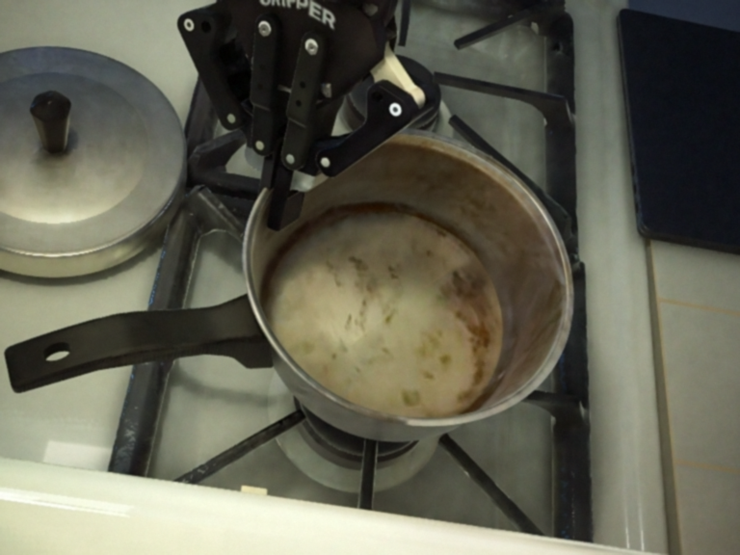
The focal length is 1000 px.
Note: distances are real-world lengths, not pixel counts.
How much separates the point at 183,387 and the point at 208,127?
0.565 feet

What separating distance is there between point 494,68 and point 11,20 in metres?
0.350

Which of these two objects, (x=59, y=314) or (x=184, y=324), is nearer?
(x=184, y=324)

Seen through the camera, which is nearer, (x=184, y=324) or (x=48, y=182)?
(x=184, y=324)

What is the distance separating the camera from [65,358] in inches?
16.92

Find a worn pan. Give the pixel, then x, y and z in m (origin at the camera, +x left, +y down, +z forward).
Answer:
(462,286), at (-0.051, 0.005, 0.551)

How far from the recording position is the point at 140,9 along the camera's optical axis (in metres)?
0.690

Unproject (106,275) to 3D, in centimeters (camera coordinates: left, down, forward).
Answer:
(15.3, -0.1, 58.0)

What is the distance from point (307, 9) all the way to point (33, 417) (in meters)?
0.260

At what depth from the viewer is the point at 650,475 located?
57.7cm

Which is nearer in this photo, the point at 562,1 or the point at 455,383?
the point at 455,383

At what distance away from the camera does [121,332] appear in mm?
439

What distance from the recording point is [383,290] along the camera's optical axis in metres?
0.539

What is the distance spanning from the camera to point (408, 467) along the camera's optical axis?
58.4cm

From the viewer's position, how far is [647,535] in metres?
0.558

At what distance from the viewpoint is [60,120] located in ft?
1.816

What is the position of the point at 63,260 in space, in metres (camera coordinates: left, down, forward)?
(0.169, -0.009, 0.552)

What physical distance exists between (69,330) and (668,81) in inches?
19.33
